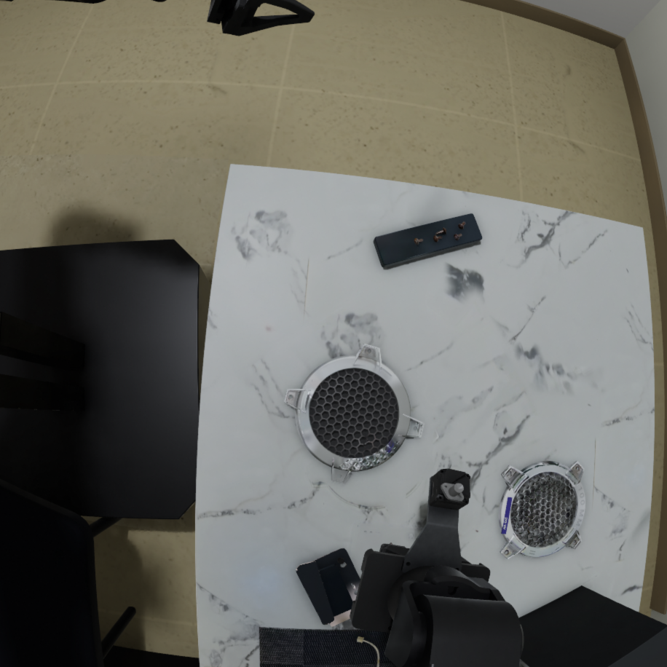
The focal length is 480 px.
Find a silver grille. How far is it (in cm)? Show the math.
Position in the image: (368, 402)
Edge pixels: (325, 361), (380, 464)
Size in pixels = √((380 − 325)² + (464 − 361)²) = 117 px
Physical size ≈ 11.5 cm
Distance = focal length × physical size ÷ size in pixels = 480 × 11.5 ÷ 117 = 47.2 cm
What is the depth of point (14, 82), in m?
1.212
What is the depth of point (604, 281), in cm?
56.4
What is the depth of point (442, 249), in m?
0.514
